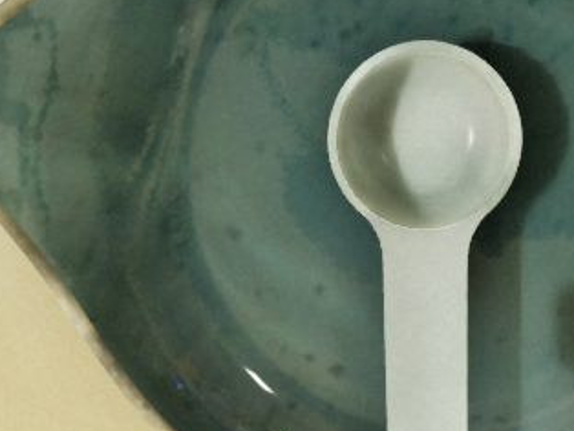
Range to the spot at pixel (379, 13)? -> Its depth is about 195 mm.
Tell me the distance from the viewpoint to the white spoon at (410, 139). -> Close to 197 mm.
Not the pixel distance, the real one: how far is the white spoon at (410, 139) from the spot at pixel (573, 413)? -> Looks like 87 mm.
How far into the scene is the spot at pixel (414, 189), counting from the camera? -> The spot at pixel (414, 189) sits about 198 mm away.
